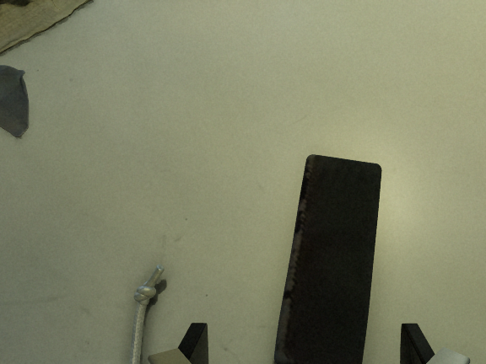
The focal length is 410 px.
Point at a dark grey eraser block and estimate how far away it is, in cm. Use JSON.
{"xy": [311, 334], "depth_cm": 22.5}
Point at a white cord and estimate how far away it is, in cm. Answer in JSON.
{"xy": [147, 289], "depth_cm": 24.9}
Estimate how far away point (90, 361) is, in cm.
24.8
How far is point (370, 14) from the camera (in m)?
0.341
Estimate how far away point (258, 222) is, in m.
0.278
